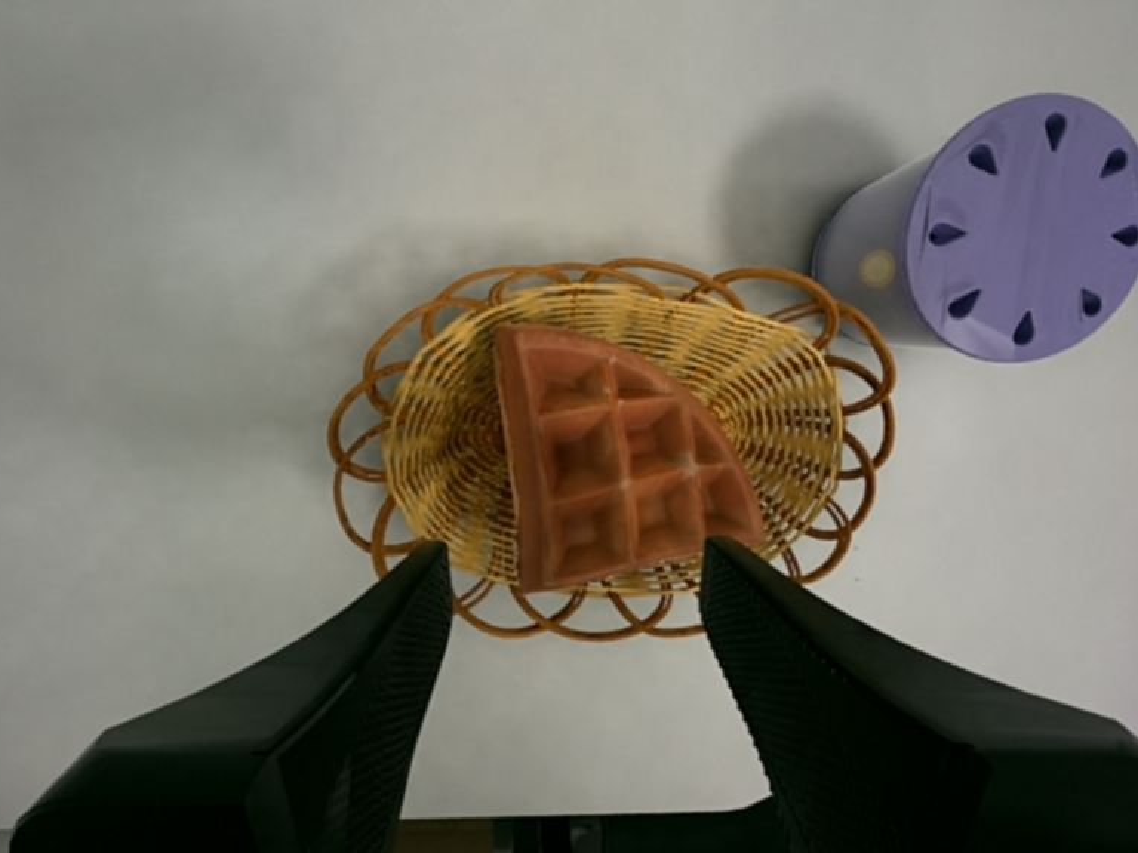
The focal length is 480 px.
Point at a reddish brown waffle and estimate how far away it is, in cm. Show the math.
Location: (600, 513)
Endpoints: (619, 345), (641, 566)
Size in pixels = √((641 − 619)² + (566 − 345)²) = 222 px
Physical size ≈ 6.8 cm
Distance = focal length × physical size / size in pixels = 480 × 6.8 / 222 = 14.7 cm
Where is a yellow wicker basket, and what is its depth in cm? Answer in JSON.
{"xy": [476, 376], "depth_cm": 17.5}
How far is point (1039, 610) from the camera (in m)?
0.23
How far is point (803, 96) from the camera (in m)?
0.18
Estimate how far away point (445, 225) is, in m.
0.18
